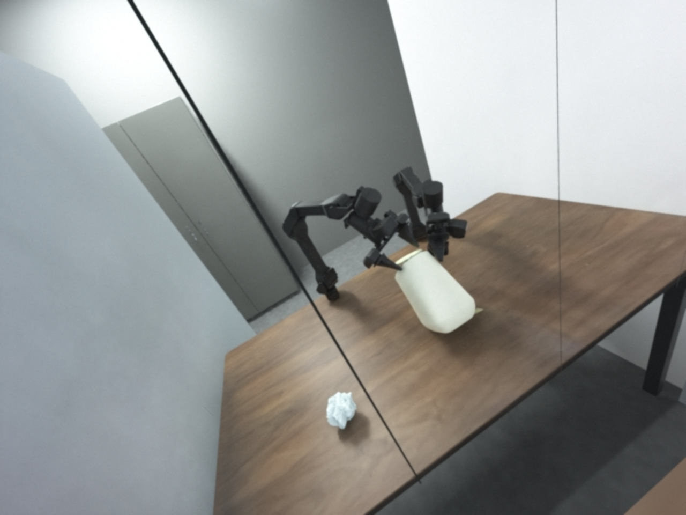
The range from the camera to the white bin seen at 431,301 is 68.3 cm.
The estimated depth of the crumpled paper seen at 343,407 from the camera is 61.2 cm.
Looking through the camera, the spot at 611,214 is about 87.0 cm away.
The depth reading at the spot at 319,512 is 51.8 cm.
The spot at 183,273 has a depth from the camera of 111.3 cm.
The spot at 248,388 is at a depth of 86.7 cm.
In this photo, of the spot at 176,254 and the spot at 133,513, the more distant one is the spot at 176,254.
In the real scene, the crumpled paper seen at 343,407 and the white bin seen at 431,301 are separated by 33.7 cm, point to point.
